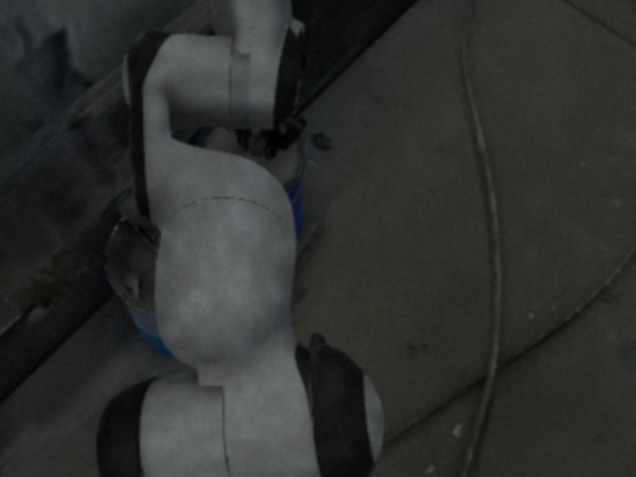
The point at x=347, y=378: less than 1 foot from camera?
nope

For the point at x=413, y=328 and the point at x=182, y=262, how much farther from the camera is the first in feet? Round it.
2

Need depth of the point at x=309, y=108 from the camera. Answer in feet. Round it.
5

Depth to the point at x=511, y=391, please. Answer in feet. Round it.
4

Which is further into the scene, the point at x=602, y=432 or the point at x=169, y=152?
point at x=602, y=432

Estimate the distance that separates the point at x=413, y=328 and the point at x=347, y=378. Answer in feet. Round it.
2

